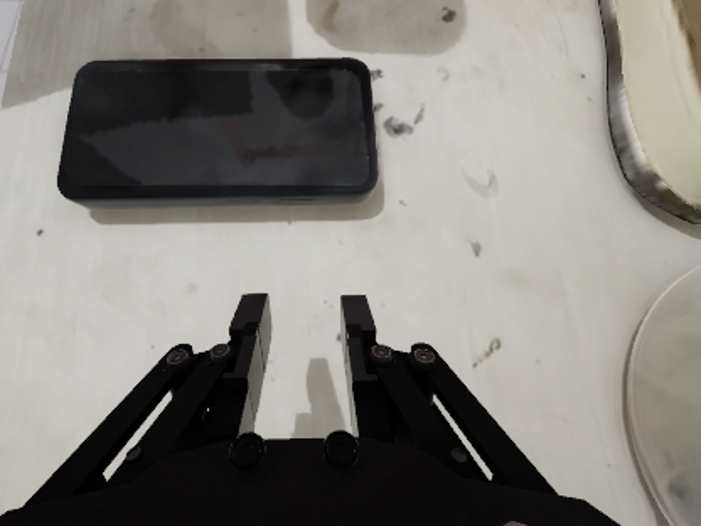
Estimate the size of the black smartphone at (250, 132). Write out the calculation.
Real size ≈ 16.2 cm
Opposite edges: (64, 134), (375, 131)
Apparent size = √((375 - 64)² + (134 - 131)²) = 311 px
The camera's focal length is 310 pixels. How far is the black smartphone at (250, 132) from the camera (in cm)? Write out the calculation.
Distance = focal length · real size / apparent size = 310 · 16.2 / 311 = 16.1 cm
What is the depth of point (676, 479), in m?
0.12
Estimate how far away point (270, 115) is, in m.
0.17
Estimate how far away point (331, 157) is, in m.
0.16
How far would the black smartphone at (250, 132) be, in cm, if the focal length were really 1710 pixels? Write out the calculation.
Distance = focal length · real size / apparent size = 1710 · 16.2 / 311 = 89.1 cm
